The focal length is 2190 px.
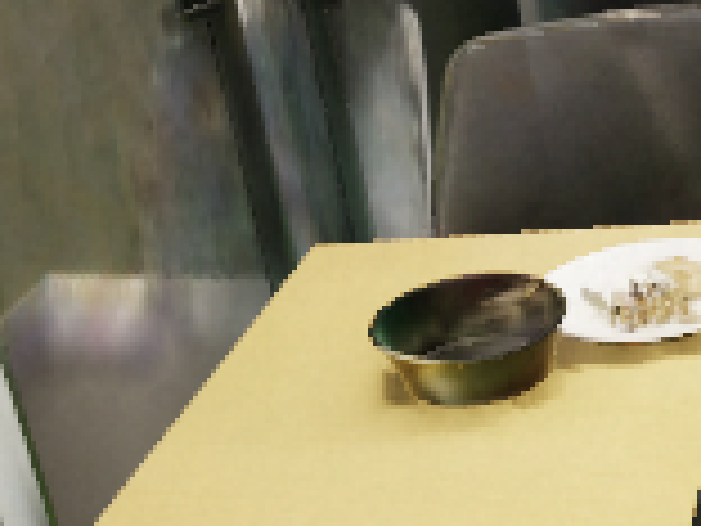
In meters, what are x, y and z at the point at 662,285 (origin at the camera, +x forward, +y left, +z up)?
(2.059, -0.294, -0.020)

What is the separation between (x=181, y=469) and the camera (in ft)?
6.31

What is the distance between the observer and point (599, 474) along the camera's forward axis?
69.25 inches

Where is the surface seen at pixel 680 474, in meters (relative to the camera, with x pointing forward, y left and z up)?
(1.731, -0.262, -0.168)

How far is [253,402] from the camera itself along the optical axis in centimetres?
202.2

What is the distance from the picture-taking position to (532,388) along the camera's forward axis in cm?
193.1

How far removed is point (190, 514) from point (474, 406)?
26.6cm

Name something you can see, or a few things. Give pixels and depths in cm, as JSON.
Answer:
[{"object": "black bowl", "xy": [451, 334], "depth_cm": 203.7}]

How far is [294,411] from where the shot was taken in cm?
198.7

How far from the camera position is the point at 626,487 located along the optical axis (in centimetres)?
172.9

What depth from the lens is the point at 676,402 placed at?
6.069ft

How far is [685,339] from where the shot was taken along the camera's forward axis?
6.439ft
